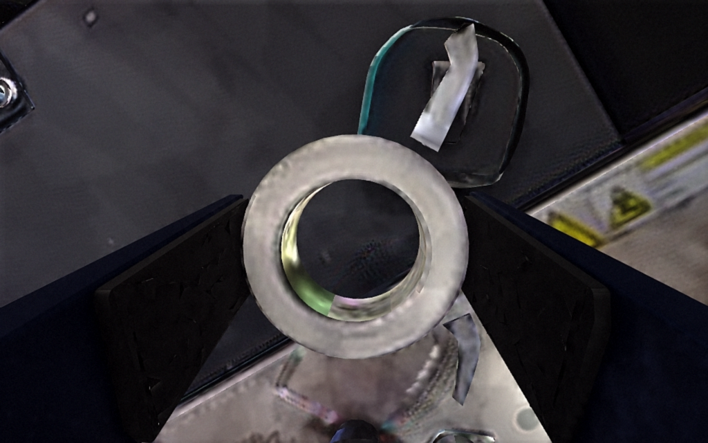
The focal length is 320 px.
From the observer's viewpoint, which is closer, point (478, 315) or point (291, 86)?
point (478, 315)

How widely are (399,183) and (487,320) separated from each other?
0.116ft

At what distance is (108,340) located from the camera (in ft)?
0.131

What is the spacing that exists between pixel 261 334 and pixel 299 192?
149mm

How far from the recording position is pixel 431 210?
0.075 m

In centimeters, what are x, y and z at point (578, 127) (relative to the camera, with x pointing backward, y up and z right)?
(-17.6, 5.2, 12.5)

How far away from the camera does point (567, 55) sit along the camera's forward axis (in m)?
0.174

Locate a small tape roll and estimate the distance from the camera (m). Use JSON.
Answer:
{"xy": [436, 203], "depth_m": 0.075}

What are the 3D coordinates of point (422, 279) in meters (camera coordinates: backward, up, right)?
(-0.078, -0.014, 0.017)

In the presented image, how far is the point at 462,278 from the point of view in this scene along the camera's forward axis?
3.04 inches

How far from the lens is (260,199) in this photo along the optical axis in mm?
76

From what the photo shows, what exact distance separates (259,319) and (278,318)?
0.415ft

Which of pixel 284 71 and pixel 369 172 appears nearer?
pixel 369 172

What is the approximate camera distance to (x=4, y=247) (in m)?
0.202

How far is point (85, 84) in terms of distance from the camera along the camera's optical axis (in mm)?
192

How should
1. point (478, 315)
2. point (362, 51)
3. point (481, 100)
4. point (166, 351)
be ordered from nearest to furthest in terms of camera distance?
point (166, 351), point (478, 315), point (481, 100), point (362, 51)

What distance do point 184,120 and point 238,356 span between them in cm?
14.8

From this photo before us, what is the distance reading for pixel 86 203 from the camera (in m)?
0.197
